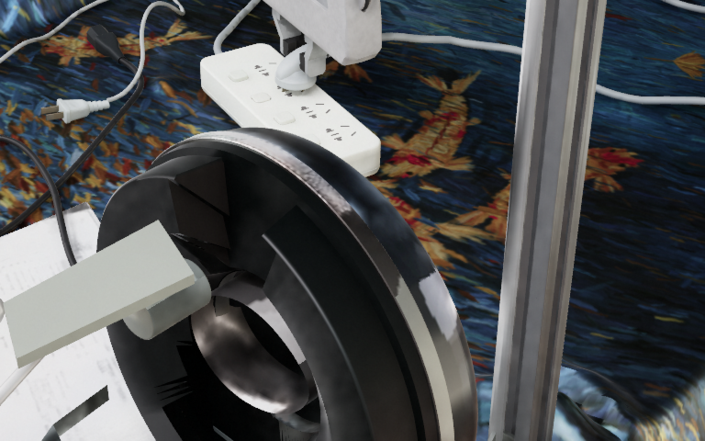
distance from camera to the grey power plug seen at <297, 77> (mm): 1177
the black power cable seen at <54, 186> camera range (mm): 1091
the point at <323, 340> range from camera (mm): 634
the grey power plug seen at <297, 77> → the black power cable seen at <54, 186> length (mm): 231
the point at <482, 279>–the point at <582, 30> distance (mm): 376
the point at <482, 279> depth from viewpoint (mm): 1025
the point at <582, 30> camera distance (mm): 676
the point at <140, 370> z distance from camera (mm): 794
